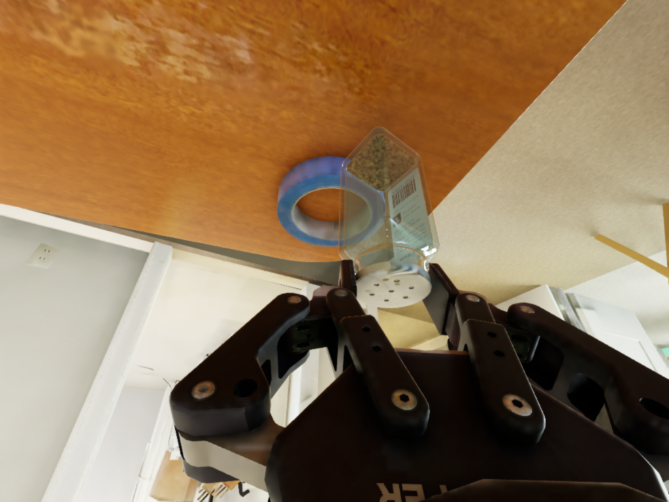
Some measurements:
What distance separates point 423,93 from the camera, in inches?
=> 9.0 in
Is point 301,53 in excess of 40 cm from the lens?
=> no
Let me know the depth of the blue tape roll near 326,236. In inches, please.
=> 13.2 in
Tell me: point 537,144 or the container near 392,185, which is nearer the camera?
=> the container near 392,185
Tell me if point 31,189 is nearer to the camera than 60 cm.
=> yes
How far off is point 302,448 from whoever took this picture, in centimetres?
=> 6.3 cm
